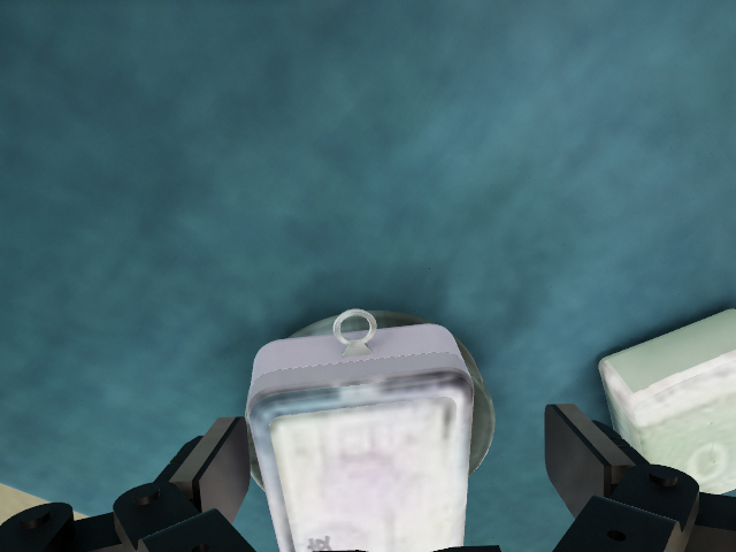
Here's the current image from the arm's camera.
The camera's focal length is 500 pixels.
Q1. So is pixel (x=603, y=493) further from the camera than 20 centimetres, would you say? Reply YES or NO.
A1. NO

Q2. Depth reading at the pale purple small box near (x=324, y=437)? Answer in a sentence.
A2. It's 13.4 centimetres away.

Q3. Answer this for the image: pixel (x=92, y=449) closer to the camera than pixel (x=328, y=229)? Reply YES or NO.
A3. NO

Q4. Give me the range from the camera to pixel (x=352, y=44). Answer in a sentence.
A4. Its depth is about 12.7 centimetres.

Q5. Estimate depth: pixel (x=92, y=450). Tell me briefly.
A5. 18.5 centimetres.

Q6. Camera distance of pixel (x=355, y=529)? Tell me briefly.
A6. 15.5 centimetres.

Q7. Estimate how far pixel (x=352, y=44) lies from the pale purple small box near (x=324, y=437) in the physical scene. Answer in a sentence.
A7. It comes to 10.3 centimetres.

